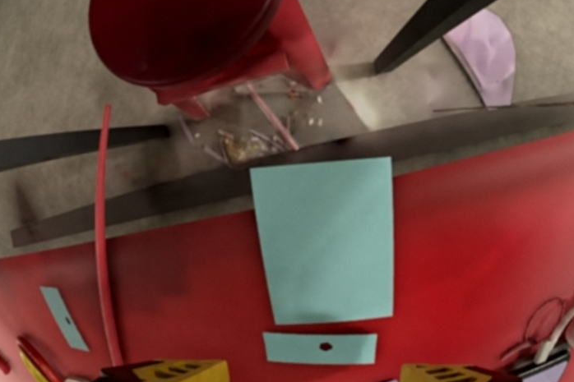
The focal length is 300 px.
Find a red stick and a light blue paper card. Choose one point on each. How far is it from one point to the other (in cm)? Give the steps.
Red stick: at (113, 347), depth: about 14.7 cm
Light blue paper card: at (325, 223), depth: about 13.6 cm
Offset in the image plane: about 18.0 cm
Depth offset = 14.7 - 13.6 = 1.1 cm
Straight-line distance = sqrt(offset in the image plane^2 + depth offset^2) = sqrt(18.0^2 + 1.1^2) = 18.0 cm
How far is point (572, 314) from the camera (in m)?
0.135
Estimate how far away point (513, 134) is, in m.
0.844
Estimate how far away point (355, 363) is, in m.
0.150
